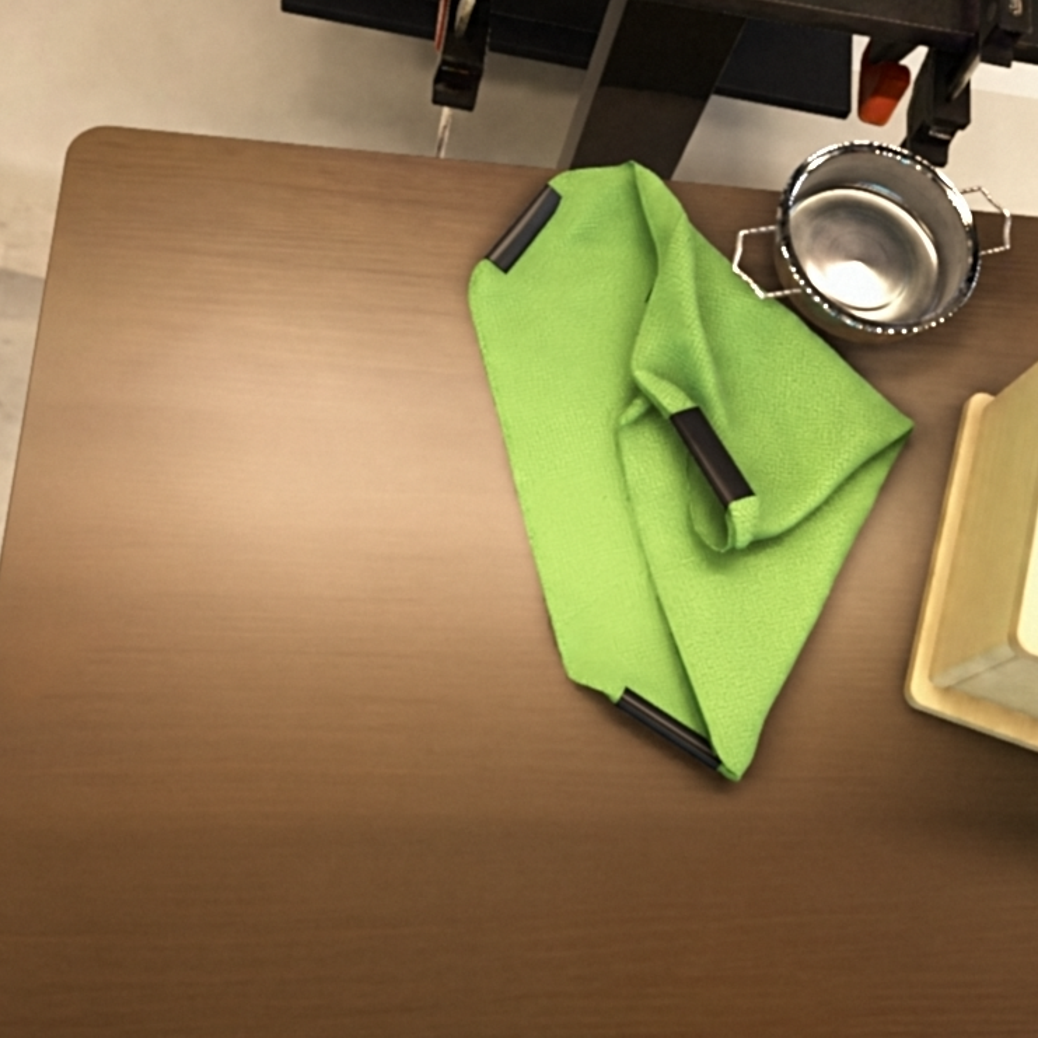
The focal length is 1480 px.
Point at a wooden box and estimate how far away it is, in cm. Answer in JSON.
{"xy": [998, 645], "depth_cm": 56.7}
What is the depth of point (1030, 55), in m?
0.793
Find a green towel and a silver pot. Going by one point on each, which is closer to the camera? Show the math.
Green towel: at (670, 364), depth ~ 64.9 cm
Silver pot: at (842, 227), depth ~ 71.9 cm
Comparison: 64.9 < 71.9
Answer: green towel
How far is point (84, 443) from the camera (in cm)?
59.1
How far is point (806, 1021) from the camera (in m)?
0.571
